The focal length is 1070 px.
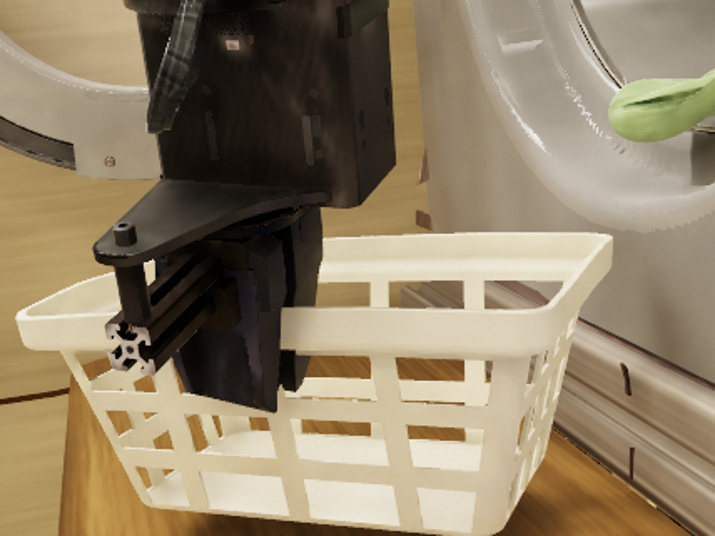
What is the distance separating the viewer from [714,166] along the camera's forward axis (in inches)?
12.95

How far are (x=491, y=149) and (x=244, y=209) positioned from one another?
0.752ft

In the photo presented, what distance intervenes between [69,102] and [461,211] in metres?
0.176

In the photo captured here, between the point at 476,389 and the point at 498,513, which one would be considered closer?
the point at 498,513

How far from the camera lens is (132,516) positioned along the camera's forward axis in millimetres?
333

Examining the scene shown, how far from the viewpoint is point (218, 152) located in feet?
0.735

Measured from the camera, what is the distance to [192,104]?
0.725 ft

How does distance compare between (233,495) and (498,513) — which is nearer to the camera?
(498,513)

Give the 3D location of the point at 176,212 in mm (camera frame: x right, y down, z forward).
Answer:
(-37, -11, 214)

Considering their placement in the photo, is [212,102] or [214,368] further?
[214,368]

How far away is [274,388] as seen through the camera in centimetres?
25.7

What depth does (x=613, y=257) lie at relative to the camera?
340 mm

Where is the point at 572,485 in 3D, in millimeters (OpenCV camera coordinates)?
(66, 67, 331)

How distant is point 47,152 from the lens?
0.463m

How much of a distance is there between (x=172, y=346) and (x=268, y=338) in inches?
1.36

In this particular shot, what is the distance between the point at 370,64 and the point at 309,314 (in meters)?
0.063

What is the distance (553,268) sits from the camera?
322 millimetres
